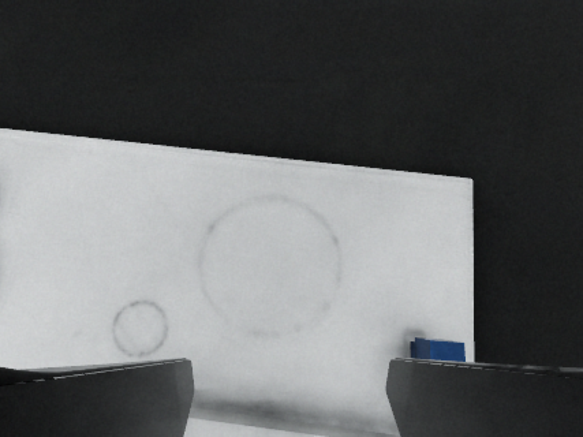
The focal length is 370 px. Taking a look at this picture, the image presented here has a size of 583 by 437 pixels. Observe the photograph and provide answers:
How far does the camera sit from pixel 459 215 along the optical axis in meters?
0.172

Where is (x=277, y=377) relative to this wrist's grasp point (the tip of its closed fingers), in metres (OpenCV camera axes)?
(-0.005, 0.023, 0.050)

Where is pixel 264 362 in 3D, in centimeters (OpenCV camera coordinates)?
(-1.2, 6.0, 15.4)

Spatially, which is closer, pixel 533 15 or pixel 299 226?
pixel 299 226

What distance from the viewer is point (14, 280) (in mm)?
158

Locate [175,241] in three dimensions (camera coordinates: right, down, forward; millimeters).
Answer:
(-53, 10, 165)

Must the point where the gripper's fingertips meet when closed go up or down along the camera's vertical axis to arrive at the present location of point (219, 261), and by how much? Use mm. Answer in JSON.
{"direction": "up", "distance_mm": 24}

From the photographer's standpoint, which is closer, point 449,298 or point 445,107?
point 449,298

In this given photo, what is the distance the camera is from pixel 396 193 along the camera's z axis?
0.571ft

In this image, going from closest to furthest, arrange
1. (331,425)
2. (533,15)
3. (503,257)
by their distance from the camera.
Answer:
1. (331,425)
2. (503,257)
3. (533,15)

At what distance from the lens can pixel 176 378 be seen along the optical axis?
0.277 ft

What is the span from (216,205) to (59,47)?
0.127m

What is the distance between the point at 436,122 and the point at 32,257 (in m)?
0.202

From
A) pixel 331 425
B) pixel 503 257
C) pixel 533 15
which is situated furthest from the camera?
pixel 533 15

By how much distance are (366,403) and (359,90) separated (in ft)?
0.482

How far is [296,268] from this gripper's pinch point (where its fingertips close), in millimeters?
65

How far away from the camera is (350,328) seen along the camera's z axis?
6.25 inches

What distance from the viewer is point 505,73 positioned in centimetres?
19.8

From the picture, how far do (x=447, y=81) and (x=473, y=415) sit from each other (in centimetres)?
17.6

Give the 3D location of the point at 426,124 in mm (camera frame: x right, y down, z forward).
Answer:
(67, -47, 190)

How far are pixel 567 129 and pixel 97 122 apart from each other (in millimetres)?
236

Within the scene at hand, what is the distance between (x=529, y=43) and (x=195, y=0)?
181mm

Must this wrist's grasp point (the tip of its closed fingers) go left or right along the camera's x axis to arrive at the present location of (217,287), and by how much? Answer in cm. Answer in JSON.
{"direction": "left", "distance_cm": 3.2}

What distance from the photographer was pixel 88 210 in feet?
0.548

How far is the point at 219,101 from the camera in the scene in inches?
7.45

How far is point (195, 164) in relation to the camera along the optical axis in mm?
174

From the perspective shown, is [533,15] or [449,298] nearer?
[449,298]
